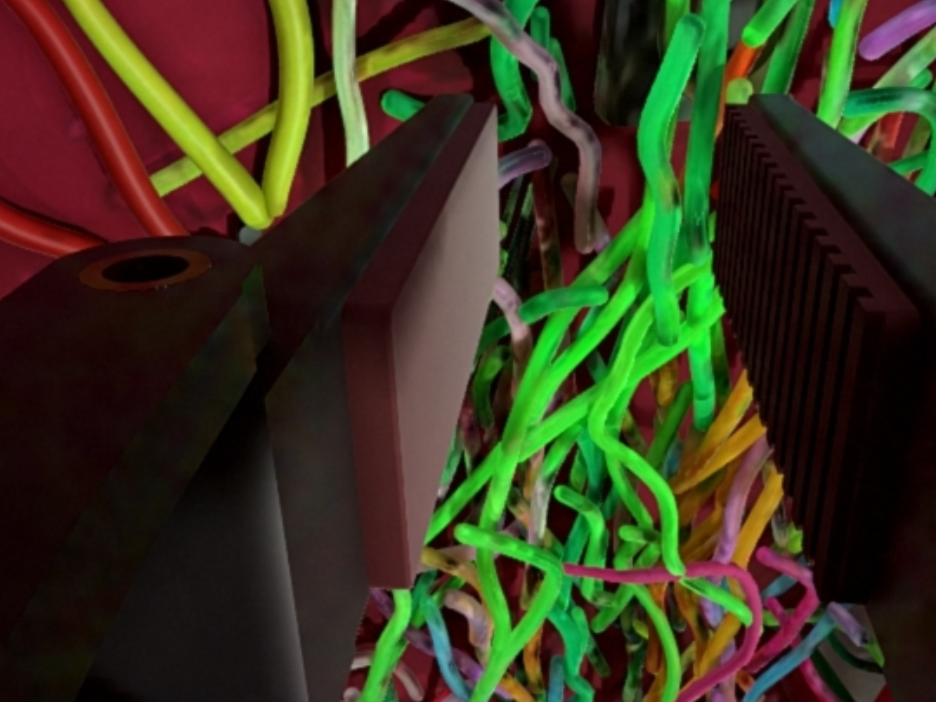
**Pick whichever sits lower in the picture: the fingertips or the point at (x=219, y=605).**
The point at (x=219, y=605)

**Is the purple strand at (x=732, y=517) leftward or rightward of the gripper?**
Right

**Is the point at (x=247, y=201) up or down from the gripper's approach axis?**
Down

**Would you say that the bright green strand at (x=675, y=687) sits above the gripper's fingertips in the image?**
No

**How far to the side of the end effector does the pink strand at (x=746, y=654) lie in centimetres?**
6.2 centimeters right

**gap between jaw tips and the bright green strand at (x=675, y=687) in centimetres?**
29.4 centimeters

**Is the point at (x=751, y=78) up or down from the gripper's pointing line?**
Down

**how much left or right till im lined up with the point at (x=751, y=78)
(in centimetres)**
4.3 centimeters right

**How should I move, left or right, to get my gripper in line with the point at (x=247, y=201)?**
Left

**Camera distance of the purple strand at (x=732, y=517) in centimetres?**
32.0 centimeters

